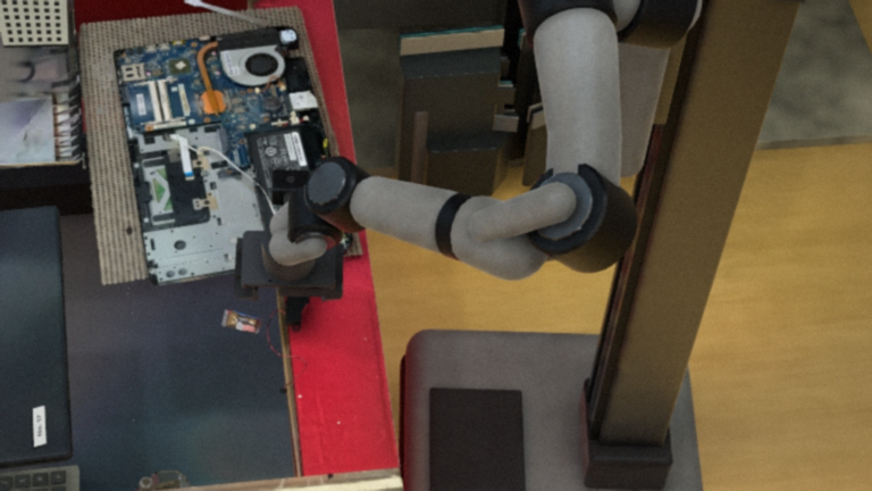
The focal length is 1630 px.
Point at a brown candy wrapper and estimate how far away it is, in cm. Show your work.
Pixel: (254, 325)
Edge pixels: (223, 317), (261, 326)
Apparent size = √((261 − 223)² + (326 − 317)²) = 39 px
True size ≈ 4.5 cm
Depth = focal length × true size ÷ apparent size = 1630 × 4.5 ÷ 39 = 188.1 cm
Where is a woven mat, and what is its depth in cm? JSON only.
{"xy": [101, 157], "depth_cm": 201.4}
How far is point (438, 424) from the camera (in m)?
2.584
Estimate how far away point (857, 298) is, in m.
3.048
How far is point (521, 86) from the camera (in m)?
3.005
